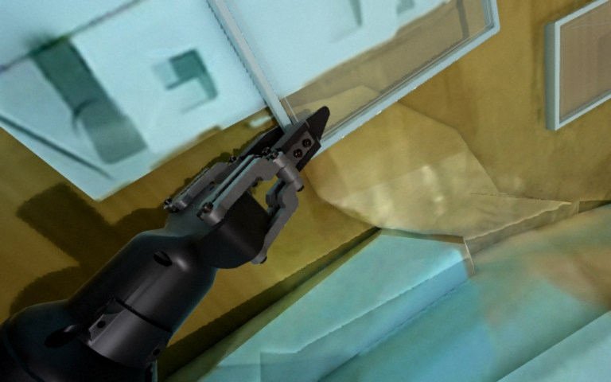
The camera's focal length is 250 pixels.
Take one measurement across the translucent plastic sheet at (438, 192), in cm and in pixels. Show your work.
Physical size: about 12.5 cm
Edges: (420, 233), (463, 141)
Size in pixels = sqrt((463 - 420)^2 + (233 - 141)^2) = 102 px
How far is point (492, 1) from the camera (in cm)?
23.2
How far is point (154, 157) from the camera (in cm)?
19.8
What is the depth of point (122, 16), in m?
0.168
